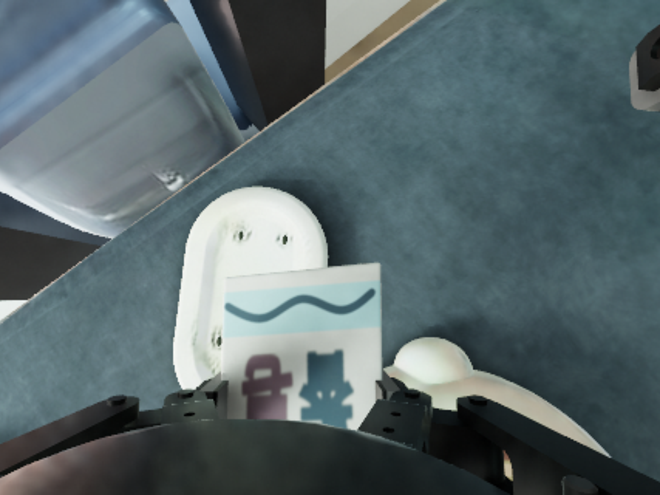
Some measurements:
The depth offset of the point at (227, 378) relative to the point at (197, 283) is -10.2 cm.
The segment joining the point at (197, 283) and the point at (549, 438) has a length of 20.6 cm.
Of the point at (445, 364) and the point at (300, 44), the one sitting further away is the point at (300, 44).
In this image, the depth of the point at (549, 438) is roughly 7.6 cm.
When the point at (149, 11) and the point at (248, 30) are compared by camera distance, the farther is the point at (248, 30).
